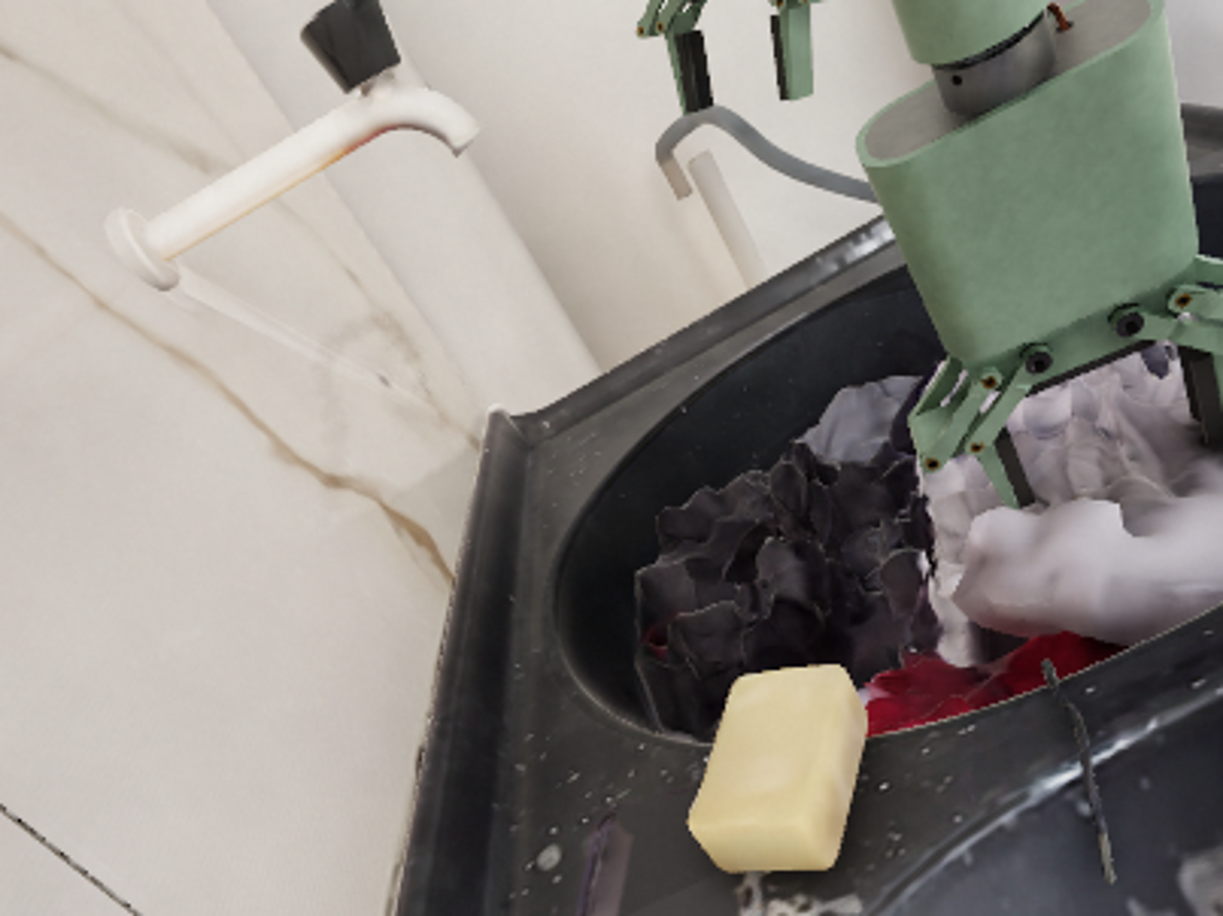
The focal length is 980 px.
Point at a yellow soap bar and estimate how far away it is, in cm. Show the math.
Position in the image: (757, 790)
Edge pixels: (755, 870), (802, 667)
Apparent size = √((802 − 755)² + (870 − 667)²) = 208 px
Physical size ≈ 7.5 cm
Distance = focal length × physical size / apparent size = 980 × 7.5 / 208 = 35.3 cm
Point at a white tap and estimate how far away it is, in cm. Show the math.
Position in the image: (350, 125)
Edge pixels: (118, 253), (450, 100)
Apparent size = √((450 − 118)² + (253 − 100)²) = 366 px
Physical size ≈ 15.1 cm
Distance = focal length × physical size / apparent size = 980 × 15.1 / 366 = 40.4 cm
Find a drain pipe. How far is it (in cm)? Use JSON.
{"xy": [729, 216], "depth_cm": 144.9}
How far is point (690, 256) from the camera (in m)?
1.567
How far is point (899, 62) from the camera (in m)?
1.453
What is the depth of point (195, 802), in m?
0.294
